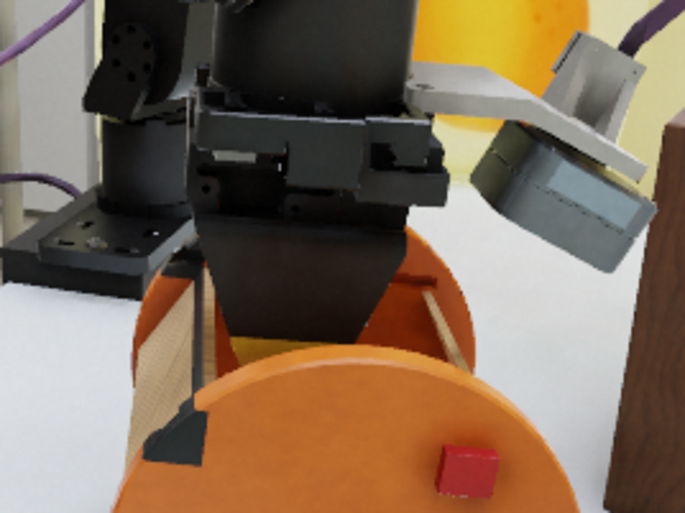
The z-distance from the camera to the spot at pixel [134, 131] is 69.2 centimeters.
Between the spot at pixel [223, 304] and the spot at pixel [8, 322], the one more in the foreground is the spot at pixel [223, 304].
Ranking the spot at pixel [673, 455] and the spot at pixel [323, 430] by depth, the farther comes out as the spot at pixel [673, 455].
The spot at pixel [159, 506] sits 30.0 centimeters from the camera.
